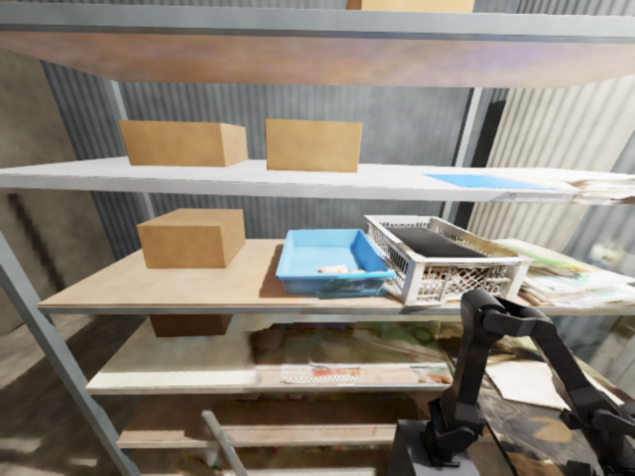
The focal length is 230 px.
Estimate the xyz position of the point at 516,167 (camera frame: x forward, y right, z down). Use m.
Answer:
(1.675, 1.465, -0.522)

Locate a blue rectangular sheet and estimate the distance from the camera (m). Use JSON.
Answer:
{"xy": [487, 184], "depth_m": 0.568}

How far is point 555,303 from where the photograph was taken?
61.3 centimetres

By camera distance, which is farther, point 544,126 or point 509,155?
point 509,155

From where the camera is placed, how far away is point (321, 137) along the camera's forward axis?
663 millimetres

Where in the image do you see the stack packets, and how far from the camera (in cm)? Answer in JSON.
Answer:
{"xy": [567, 303], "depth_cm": 61.6}

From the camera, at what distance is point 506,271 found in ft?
2.09

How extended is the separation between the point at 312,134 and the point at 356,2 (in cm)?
34.2

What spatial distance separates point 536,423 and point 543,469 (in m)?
0.13

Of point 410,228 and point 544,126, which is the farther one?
point 544,126

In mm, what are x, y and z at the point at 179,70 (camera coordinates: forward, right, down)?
(721, -439, -530)

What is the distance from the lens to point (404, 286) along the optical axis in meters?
0.65

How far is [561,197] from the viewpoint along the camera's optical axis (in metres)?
0.53

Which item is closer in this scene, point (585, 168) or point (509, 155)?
point (585, 168)

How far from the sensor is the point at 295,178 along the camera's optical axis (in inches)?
22.37

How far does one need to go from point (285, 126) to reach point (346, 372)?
825 mm

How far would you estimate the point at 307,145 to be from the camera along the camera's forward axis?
670 mm

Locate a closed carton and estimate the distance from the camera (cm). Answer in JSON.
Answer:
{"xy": [171, 234], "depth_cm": 77.6}

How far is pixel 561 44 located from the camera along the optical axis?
0.49 metres

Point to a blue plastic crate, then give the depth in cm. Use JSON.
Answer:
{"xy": [347, 242], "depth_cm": 102.5}

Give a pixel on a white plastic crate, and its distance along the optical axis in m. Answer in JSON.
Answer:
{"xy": [515, 281], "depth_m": 0.641}

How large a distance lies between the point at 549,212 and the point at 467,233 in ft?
3.79
